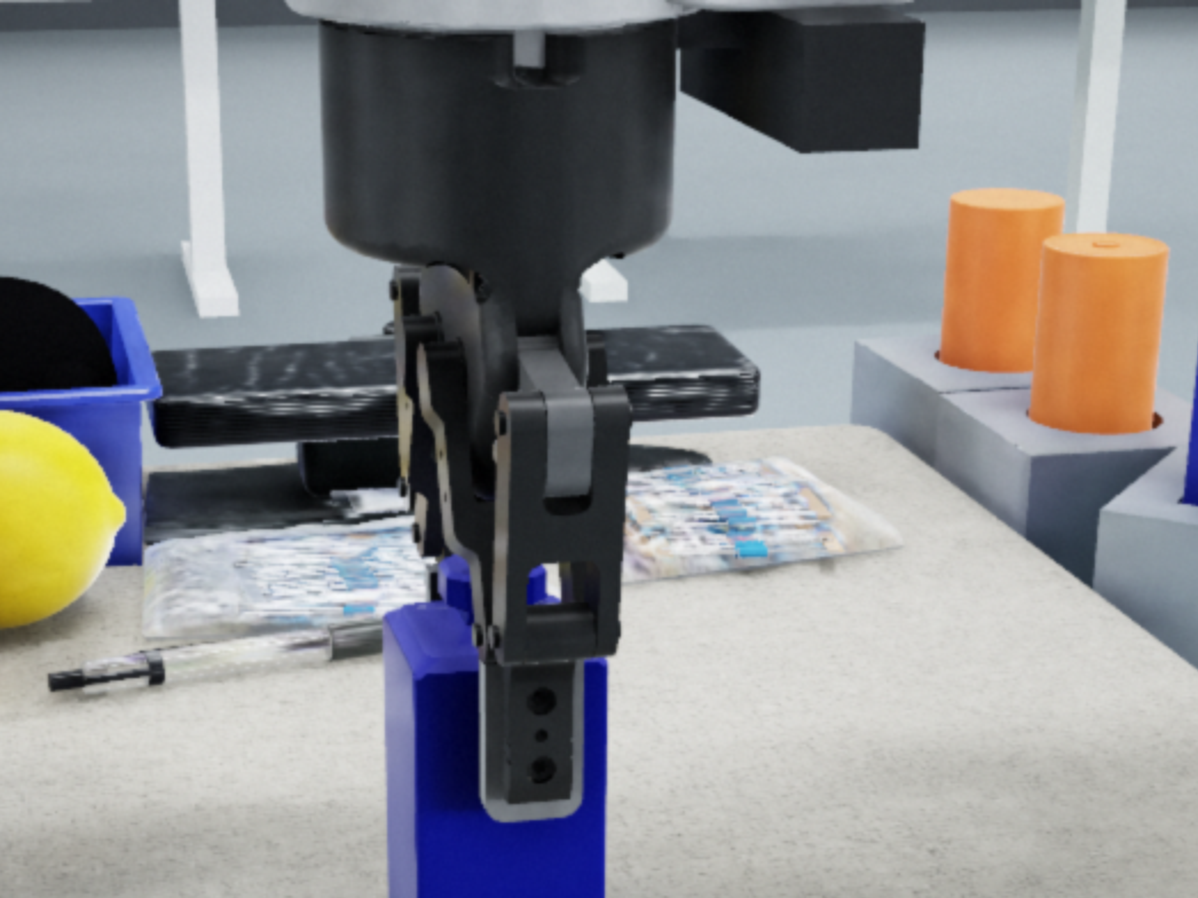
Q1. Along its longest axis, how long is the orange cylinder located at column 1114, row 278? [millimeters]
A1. about 75 mm

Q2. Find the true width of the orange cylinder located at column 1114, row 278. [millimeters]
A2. about 45 mm

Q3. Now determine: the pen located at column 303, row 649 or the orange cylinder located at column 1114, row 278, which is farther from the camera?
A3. the orange cylinder

